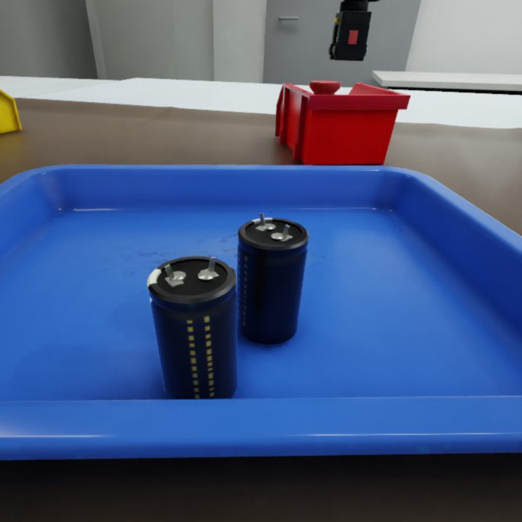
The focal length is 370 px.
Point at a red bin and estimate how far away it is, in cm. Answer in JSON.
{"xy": [350, 137], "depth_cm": 42.1}
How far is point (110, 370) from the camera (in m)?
0.161
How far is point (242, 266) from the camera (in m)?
0.159
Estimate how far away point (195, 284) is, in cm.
12.4
